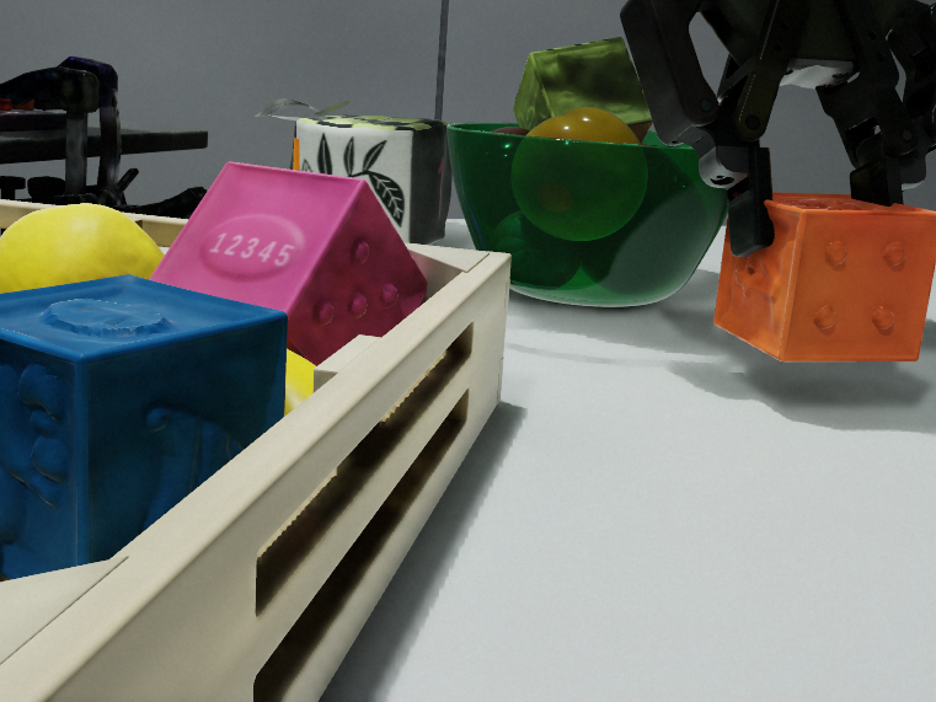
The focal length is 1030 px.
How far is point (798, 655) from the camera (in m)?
0.21
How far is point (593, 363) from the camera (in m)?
0.42
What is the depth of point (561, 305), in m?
0.52
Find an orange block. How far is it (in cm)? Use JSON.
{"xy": [843, 257], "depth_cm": 35.3}
